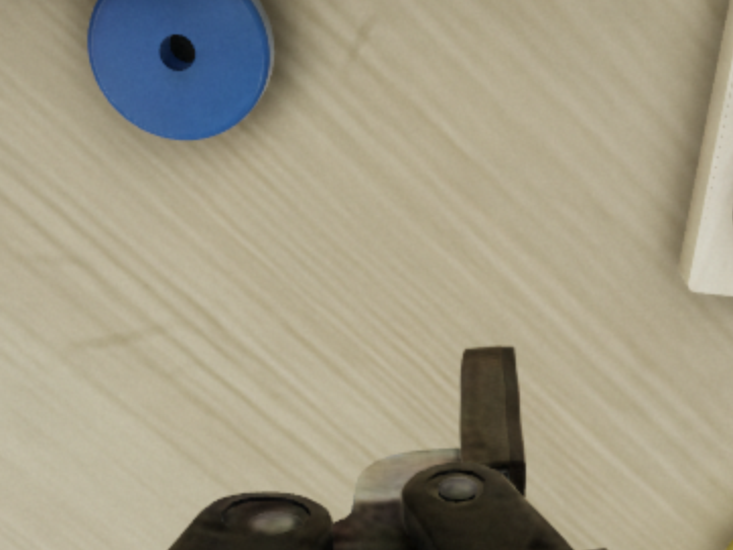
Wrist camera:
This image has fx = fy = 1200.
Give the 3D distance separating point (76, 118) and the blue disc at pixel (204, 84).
34 mm
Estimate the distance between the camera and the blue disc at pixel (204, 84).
257 mm
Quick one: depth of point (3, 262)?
285 mm
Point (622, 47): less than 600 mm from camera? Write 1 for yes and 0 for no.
1
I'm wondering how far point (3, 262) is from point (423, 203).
98 mm
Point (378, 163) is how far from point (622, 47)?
59 mm
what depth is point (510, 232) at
275 mm
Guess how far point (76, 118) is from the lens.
272 mm
